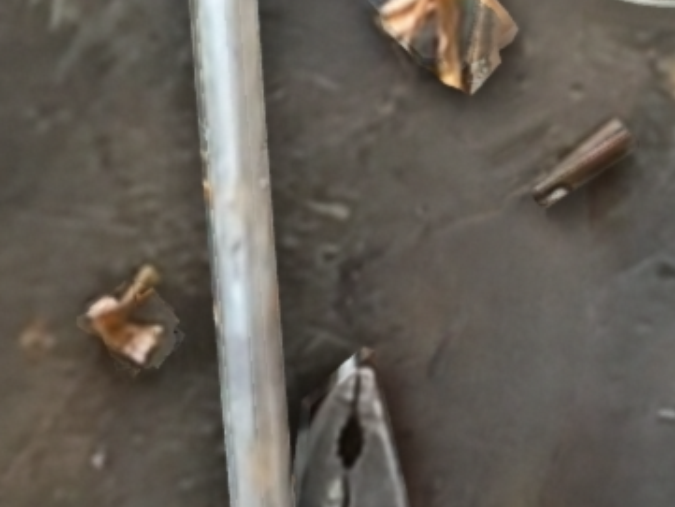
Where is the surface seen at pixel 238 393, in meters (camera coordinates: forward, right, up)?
(0.256, -0.021, -0.029)

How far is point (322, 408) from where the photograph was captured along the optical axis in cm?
27.7

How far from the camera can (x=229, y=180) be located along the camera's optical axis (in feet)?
0.839

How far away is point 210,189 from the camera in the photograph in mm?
258

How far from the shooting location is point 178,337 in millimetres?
276

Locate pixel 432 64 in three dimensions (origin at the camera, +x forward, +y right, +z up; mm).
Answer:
(288, 22, 43)

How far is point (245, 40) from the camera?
25.7cm

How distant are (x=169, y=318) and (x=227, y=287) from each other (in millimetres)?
21

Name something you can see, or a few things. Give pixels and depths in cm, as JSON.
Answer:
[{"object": "small brown cylinder", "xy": [595, 163], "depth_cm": 29.6}, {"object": "long metal rod", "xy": [229, 42], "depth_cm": 25.5}, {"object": "small crumpled scrap", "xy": [146, 337], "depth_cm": 26.9}, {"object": "crumpled orange-brown scrap", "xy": [440, 28], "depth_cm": 28.3}]

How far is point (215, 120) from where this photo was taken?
0.256 metres

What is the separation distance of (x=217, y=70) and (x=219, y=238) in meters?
0.034

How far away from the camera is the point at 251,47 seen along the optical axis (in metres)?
0.258

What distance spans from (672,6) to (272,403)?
13.7cm

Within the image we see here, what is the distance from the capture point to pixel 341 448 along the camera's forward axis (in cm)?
27.8

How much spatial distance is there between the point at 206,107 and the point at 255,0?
0.081 ft
